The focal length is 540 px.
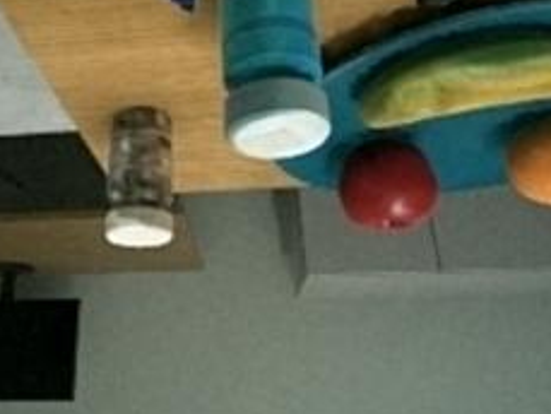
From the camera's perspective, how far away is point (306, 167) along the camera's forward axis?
0.45 meters

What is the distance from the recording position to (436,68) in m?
0.29

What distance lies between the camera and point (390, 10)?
288 mm

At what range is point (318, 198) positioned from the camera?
1.86 metres

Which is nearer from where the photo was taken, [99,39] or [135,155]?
[99,39]

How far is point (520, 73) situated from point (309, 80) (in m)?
0.12

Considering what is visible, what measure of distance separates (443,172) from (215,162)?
19.2 cm

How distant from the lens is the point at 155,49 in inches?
11.63

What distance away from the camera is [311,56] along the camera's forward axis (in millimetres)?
229

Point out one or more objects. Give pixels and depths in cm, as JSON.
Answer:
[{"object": "spice jar", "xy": [135, 179], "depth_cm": 33.6}, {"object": "orange fruit", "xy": [547, 174], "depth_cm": 39.5}, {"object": "red apple", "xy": [381, 191], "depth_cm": 40.0}, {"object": "yellow banana", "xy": [455, 66], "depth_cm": 29.1}, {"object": "blue bottle", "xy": [268, 3], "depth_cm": 22.9}]

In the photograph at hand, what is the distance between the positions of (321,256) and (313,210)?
0.15m

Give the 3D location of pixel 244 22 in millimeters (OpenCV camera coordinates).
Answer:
(-14, -79, 228)

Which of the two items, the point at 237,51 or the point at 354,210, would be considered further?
the point at 354,210

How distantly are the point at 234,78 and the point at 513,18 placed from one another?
0.15 metres

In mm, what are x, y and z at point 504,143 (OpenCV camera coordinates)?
(170, -51, 456)

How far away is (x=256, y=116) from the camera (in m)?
0.21

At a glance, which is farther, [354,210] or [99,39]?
[354,210]

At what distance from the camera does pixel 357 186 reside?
40.9 cm
